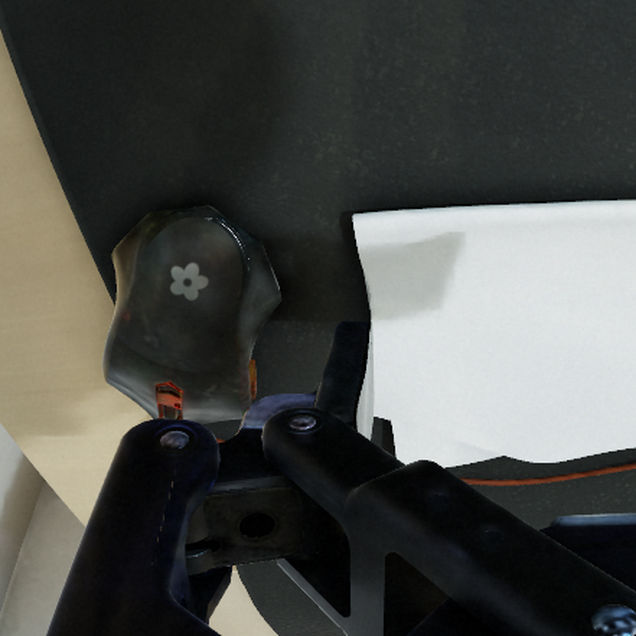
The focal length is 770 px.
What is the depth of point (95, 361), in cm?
34.0
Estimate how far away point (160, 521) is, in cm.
8.6
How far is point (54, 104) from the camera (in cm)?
25.5
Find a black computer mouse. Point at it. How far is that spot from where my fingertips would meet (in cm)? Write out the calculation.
Where the fingertips would meet: pixel (572, 342), depth ≈ 16.9 cm
Black computer mouse: pixel (183, 322), depth ≈ 27.0 cm
Ahead = object depth − fingertip depth = 27.0 − 16.9 = 10.1 cm
Right of the fingertips ≈ -12.1 cm
Down from the fingertips ≈ 0.7 cm
Total distance = √(ahead² + right² + down²) = √(10.1² + (-12.1)² + 0.7²) = 15.8 cm
